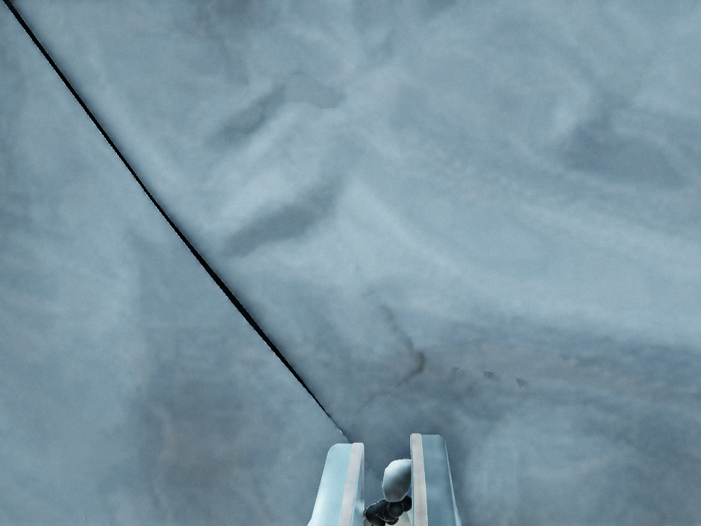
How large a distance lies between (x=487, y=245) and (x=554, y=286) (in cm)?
1.4

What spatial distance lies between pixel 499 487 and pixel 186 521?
6.9 centimetres

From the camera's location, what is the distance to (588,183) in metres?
0.099

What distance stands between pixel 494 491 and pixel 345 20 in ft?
0.338

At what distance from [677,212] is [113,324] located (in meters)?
0.108

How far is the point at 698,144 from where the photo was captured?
0.290ft

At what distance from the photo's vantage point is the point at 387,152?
106 millimetres

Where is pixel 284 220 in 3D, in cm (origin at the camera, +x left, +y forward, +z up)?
(1.3, 10.5, 0.8)

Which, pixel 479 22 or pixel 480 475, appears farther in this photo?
pixel 480 475

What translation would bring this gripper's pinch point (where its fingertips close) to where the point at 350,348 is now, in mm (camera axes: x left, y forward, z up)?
(7, 10, 26)

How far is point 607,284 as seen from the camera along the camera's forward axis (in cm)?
9.5

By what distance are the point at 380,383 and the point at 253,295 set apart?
0.033 meters

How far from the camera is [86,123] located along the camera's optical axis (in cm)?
10.6

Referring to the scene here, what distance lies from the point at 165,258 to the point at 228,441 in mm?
41

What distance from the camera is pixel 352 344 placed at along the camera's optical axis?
11.1 cm

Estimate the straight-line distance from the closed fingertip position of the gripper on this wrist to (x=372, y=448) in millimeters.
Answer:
13

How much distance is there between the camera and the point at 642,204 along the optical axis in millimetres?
96

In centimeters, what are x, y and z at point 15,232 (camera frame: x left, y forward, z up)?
(6.2, 10.4, 0.6)

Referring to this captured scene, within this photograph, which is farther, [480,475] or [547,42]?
[480,475]

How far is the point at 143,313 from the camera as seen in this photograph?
10.5 centimetres

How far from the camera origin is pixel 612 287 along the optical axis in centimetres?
9.4

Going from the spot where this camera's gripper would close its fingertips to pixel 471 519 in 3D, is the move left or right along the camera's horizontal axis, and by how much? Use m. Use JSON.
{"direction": "right", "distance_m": 0.020}

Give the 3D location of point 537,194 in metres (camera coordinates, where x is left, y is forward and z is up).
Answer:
(-0.037, 0.102, 0.013)
